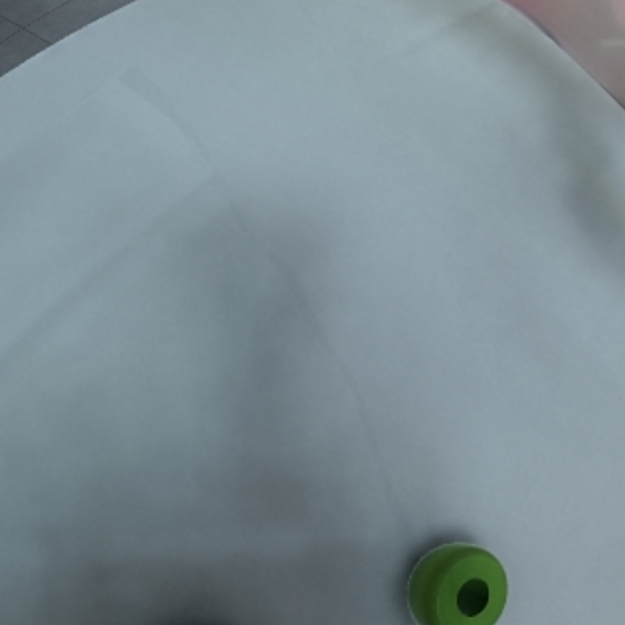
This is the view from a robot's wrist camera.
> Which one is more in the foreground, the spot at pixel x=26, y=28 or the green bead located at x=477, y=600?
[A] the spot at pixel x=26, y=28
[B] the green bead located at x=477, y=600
B
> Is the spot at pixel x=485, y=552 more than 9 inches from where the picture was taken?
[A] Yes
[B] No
B
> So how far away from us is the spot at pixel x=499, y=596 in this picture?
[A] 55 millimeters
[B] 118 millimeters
B
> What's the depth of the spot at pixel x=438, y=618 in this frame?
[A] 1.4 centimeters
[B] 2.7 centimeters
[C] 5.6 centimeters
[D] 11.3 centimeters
D
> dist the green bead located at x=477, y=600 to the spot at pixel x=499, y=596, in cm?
0.7 centimeters
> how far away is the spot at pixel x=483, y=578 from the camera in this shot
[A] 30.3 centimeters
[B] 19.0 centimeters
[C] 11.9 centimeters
C
